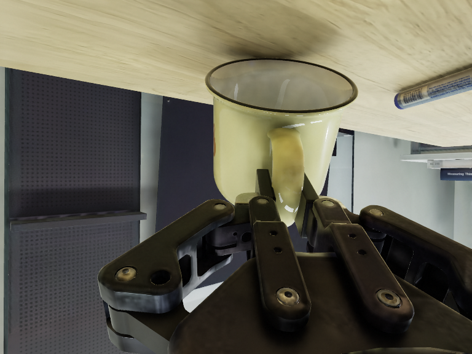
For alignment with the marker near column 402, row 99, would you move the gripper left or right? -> right
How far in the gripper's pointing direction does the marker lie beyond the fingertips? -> 155 millimetres
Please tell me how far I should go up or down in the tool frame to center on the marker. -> up 24 millimetres
